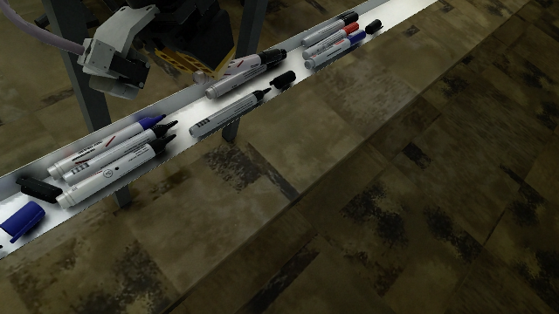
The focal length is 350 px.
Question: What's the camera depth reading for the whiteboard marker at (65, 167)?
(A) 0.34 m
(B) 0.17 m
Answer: A

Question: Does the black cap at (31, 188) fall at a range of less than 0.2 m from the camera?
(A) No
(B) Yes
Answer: A

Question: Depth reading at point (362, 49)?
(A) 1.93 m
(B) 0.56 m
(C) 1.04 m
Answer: A

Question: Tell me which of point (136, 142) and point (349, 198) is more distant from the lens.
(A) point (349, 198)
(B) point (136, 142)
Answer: A

